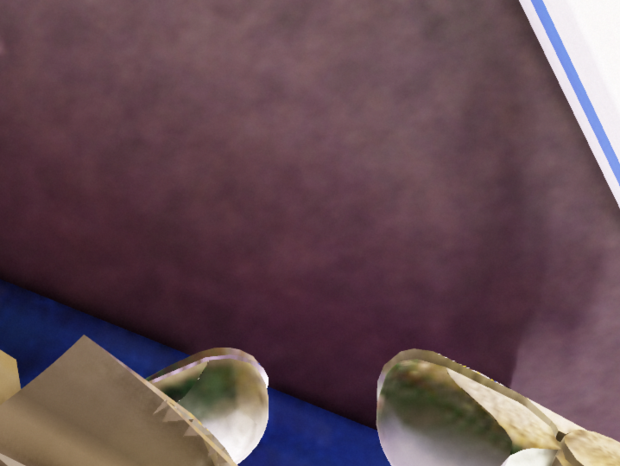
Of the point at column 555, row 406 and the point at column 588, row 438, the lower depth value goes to the point at column 588, row 438.
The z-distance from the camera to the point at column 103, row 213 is 30.9 centimeters.
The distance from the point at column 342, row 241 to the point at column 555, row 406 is 13.1 centimeters.
